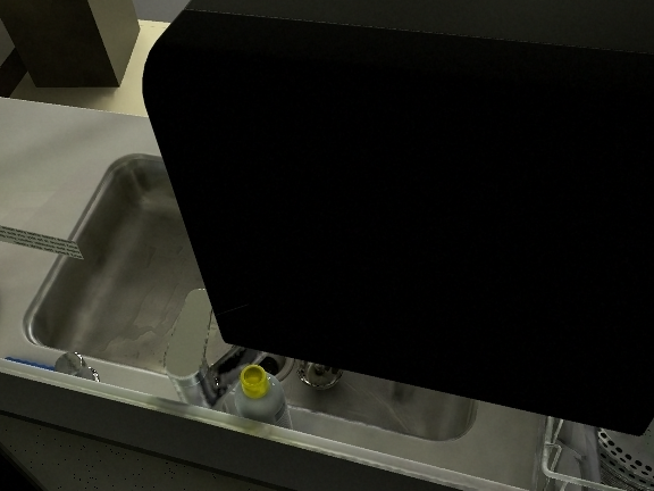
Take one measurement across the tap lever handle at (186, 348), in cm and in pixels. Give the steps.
Real span ≈ 12.5 cm
Opposite edges: (183, 386), (191, 291)
Apparent span = √((191 − 183)² + (386 − 291)²) = 95 px
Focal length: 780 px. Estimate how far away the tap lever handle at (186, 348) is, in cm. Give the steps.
Distance from the camera = focal length × real span ÷ apparent span = 780 × 12.5 ÷ 95 = 102.6 cm
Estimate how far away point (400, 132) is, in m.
0.47
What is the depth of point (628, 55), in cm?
45.4
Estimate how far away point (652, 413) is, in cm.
62.6
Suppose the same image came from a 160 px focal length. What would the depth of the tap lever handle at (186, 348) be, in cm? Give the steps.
Distance from the camera = focal length × real span ÷ apparent span = 160 × 12.5 ÷ 95 = 21.1 cm
